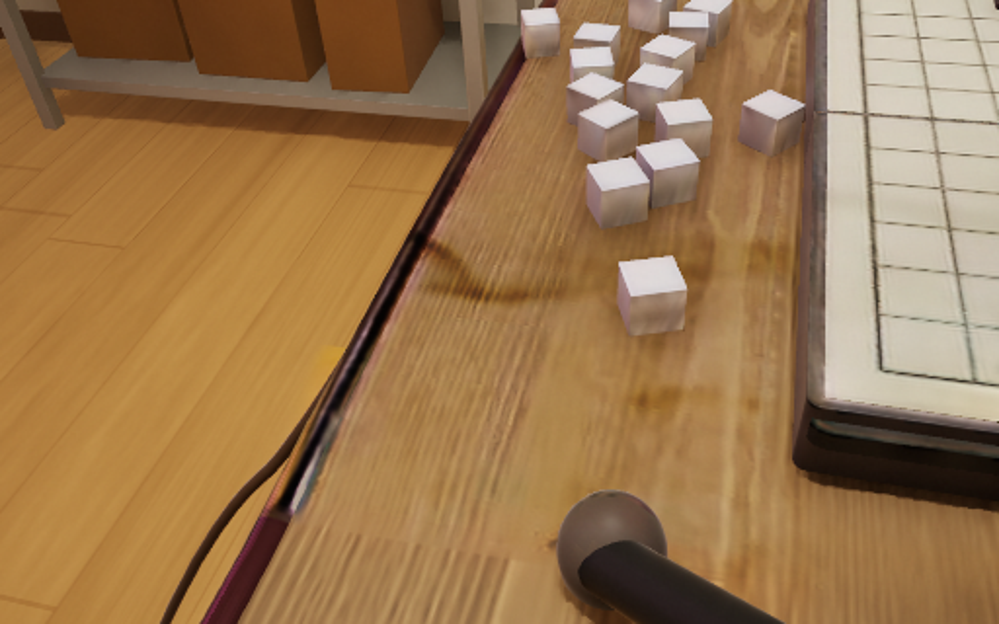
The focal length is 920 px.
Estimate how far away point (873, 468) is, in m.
0.148
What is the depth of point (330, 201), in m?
1.588
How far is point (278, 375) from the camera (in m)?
1.266
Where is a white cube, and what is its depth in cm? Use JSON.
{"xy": [664, 301], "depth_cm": 17.5}
